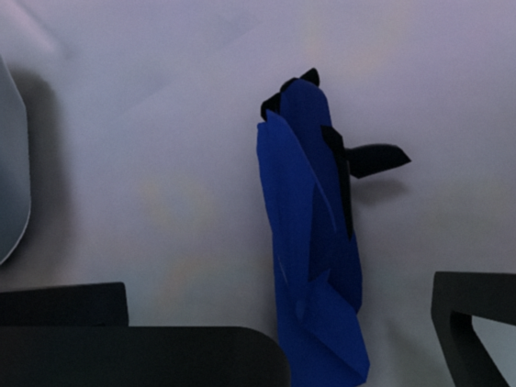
How far is the spot at pixel (0, 164) displaced vertically from the end effector's aim, in the end effector frame?
1: down by 30 millimetres
2: up by 30 millimetres
2
How far forward must the end effector still travel before its fingertips draw even with the spot at pixel (274, 130)?
1: 67 millimetres
2: 126 millimetres
1
Report fingertip-to-spot at pixel (3, 105) range.
1: 171 millimetres
2: 109 millimetres
1
Question for the scene: gripper goes 100 millimetres ahead in its facing direction — is the spot at pixel (0, 164) still beyond it?
1: No
2: Yes
1
What's the left-right and up-down distance between where the gripper is pointing and the spot at pixel (274, 130)?
1: left by 4 millimetres, then down by 44 millimetres
2: left by 4 millimetres, then up by 44 millimetres
2
How far is the spot at pixel (0, 164) displaced sideways from the gripper fingers?
1: right by 121 millimetres
2: left by 121 millimetres
2
